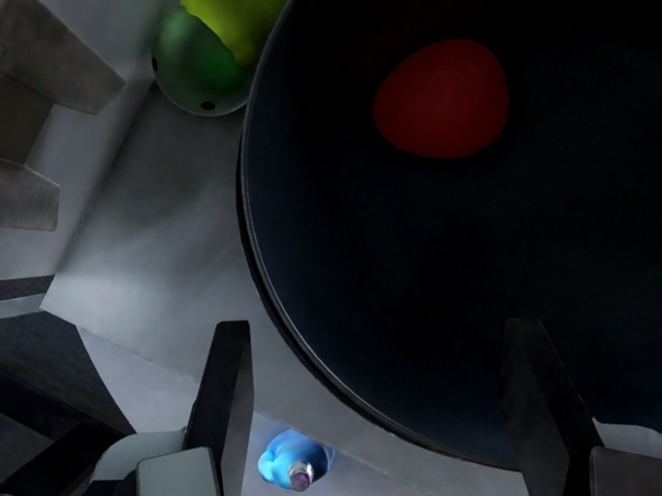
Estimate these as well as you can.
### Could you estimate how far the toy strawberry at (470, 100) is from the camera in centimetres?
Close to 20.7 cm.

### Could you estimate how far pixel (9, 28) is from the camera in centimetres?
Close to 11.3 cm.

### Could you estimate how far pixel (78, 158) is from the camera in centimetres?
Close to 21.5 cm.

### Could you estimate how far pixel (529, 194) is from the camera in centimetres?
Close to 23.6 cm.

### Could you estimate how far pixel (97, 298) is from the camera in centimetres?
Close to 24.4 cm.

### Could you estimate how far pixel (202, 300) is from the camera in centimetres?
Close to 24.5 cm.

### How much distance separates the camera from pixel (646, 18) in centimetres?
Approximately 21.7 cm.

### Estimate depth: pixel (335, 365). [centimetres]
It's about 19.5 cm away.

